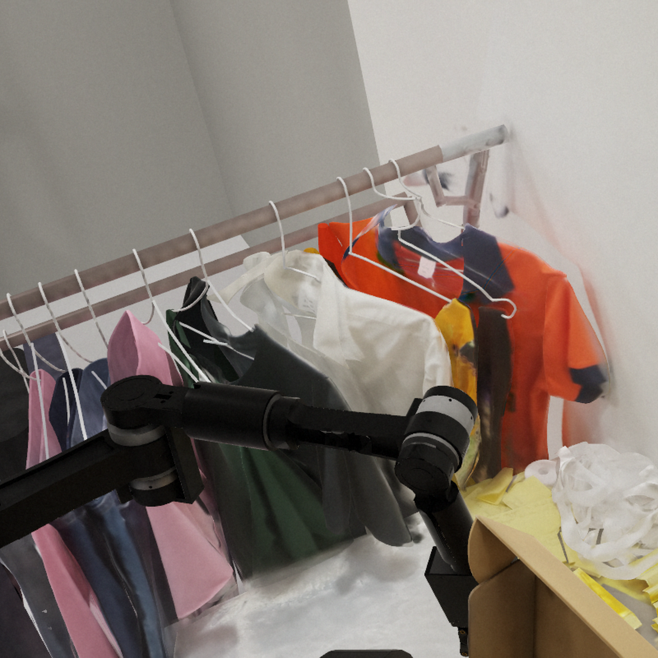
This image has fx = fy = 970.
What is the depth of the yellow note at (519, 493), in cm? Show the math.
True span ≈ 6.8 cm
Opposite edges: (502, 500), (544, 485)
Span in pixels = √((544 - 502)² + (500 - 485)²) = 45 px
Distance = focal length × true span / span in pixels = 970 × 6.8 / 45 = 146.6 cm
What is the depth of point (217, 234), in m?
1.36
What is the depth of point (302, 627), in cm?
139.3
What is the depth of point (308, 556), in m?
1.47
